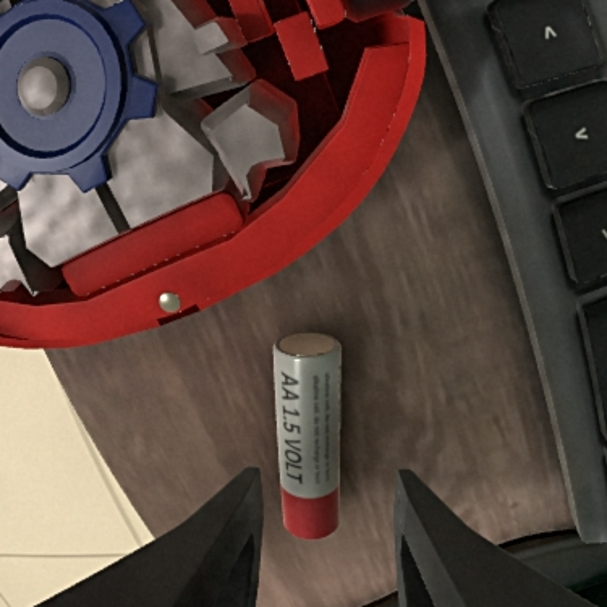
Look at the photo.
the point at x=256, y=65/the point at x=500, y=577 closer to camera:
the point at x=500, y=577
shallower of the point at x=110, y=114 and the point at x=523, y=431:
the point at x=110, y=114
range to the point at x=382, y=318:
11 centimeters
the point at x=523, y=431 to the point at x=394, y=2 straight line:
10 centimeters
